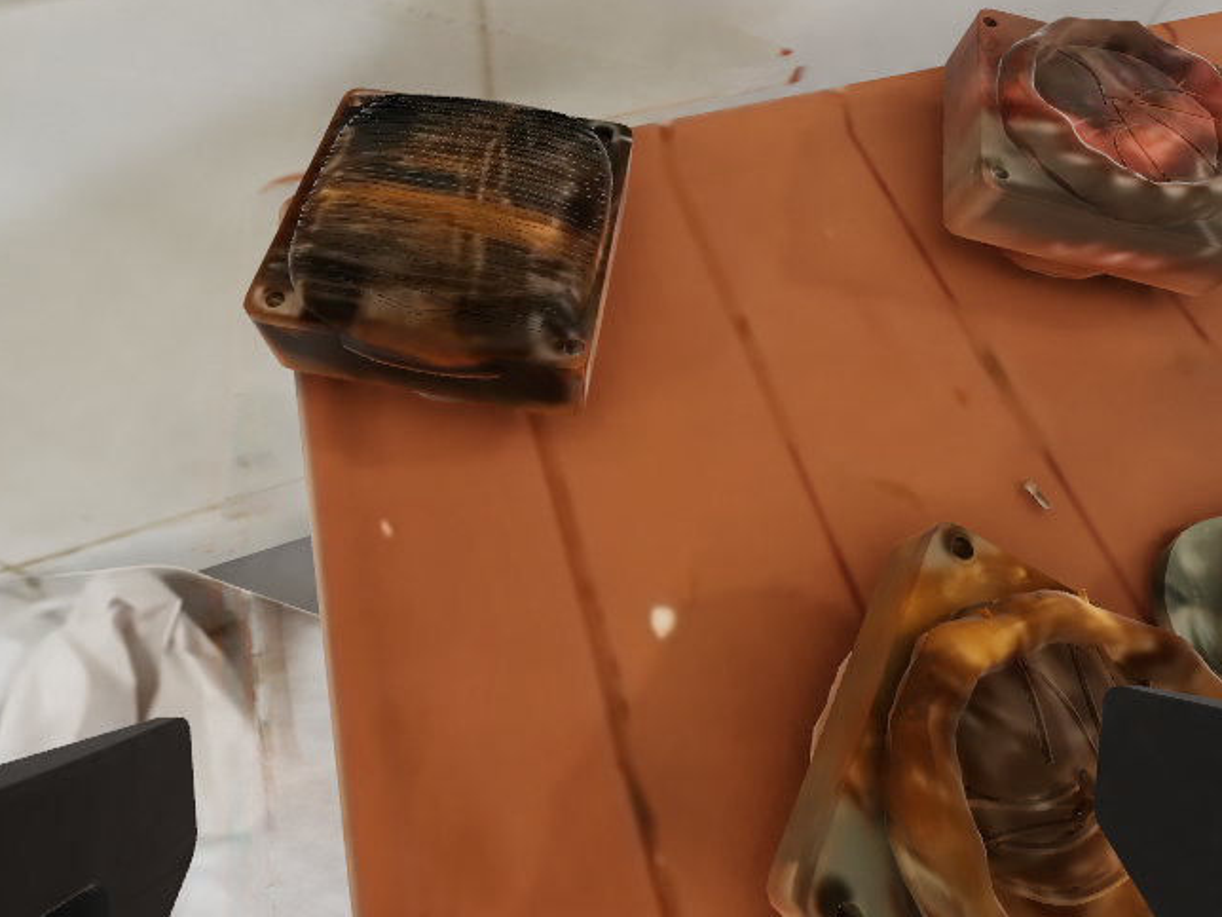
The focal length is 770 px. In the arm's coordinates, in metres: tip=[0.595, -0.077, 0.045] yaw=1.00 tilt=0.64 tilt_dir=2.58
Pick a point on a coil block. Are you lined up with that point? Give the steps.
Coil block: pixel (1171, 205)
Going straight down, the gripper lands at: (602, 783)
Gap right in the picture ≈ 0.143 m
Gap up in the picture ≈ 0.125 m
Picture right, in the arm's axes = (cos(yaw), sin(yaw)) = (cos(1.00), sin(1.00)) = (0.540, 0.841)
Picture up, in the arm's axes = (-sin(yaw), cos(yaw)) = (-0.841, 0.540)
Move = gap right × picture right + gap up × picture up = 0.143 × (0.540, 0.841) + 0.125 × (-0.841, 0.540) = (-0.028, 0.188) m
New position = tip + move = (0.595, -0.077) + (-0.028, 0.188) = (0.567, 0.111) m
Length of the move = √((-0.028)² + 0.188²) = 0.190 m
Lined up (within 0.02 m)? 0.190 ≥ 0.02, so no
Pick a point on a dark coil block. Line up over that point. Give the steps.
Dark coil block: pixel (425, 293)
Going straight down, the gripper lands at: (602, 783)
Gap right in the picture ≈ -0.037 m
Gap up in the picture ≈ 0.091 m
Picture right, in the arm's axes = (cos(yaw), sin(yaw)) = (cos(1.00), sin(1.00)) = (0.540, 0.841)
Picture up, in the arm's axes = (-sin(yaw), cos(yaw)) = (-0.841, 0.540)
Move = gap right × picture right + gap up × picture up = -0.037 × (0.540, 0.841) + 0.091 × (-0.841, 0.540) = (-0.097, 0.018) m
New position = tip + move = (0.595, -0.077) + (-0.097, 0.018) = (0.498, -0.059) m
Length of the move = √((-0.097)² + 0.018²) = 0.099 m
Lined up before the move (within 0.02 m)? 0.099 ≥ 0.02, so no
